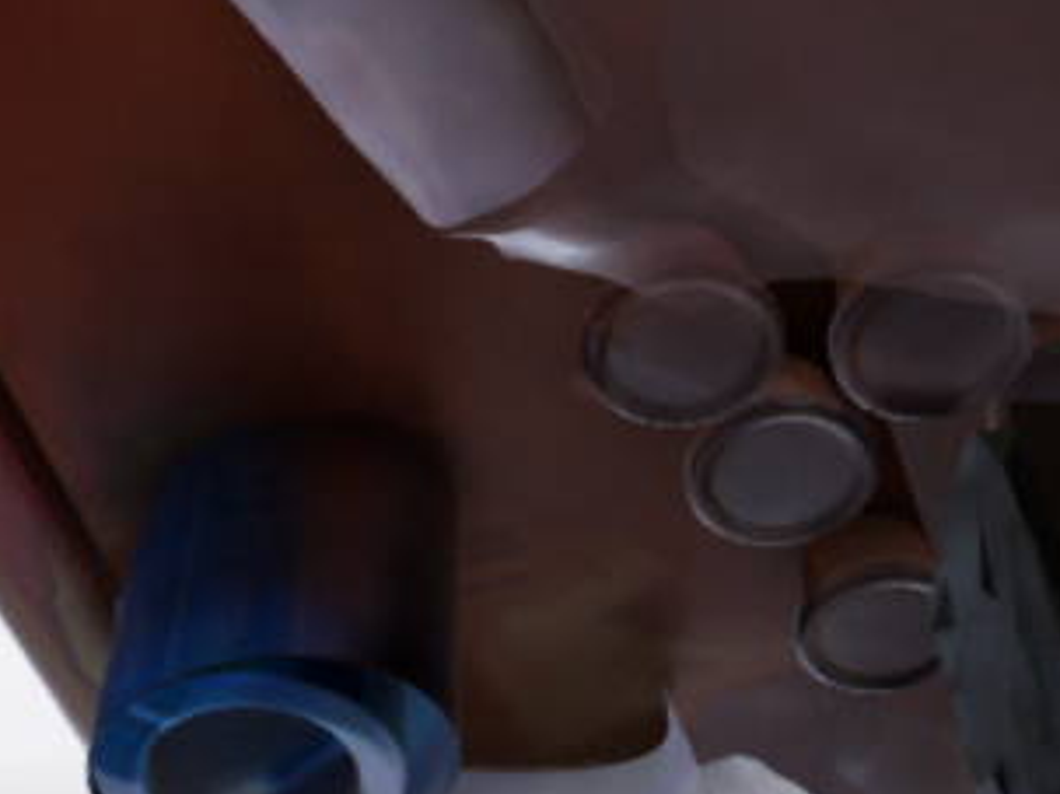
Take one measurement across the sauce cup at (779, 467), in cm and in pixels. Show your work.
True span ≈ 4.1 cm
Edges: (708, 524), (849, 411)
Span in the image = √((849 - 708)² + (524 - 411)²) = 181 px
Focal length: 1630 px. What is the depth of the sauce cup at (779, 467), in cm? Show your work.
Depth = focal length · true span / span in the image = 1630 · 4.1 / 181 = 36.9 cm
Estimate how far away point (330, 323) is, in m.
0.356
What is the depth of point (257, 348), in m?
0.360
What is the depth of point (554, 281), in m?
0.350
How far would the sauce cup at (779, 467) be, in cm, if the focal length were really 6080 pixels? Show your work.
Depth = focal length · true span / span in the image = 6080 · 4.1 / 181 = 137.7 cm
